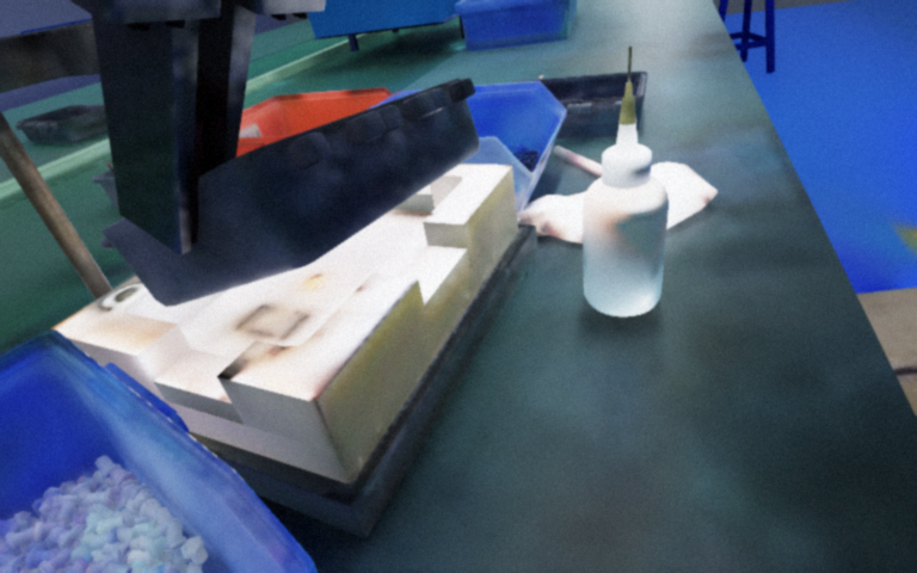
Give me the width of the white glue bottle at 617,232, please. [mm] Number only.
=> 36
Let me know the depth of the white glue bottle at 617,232. [mm] Number only.
=> 218
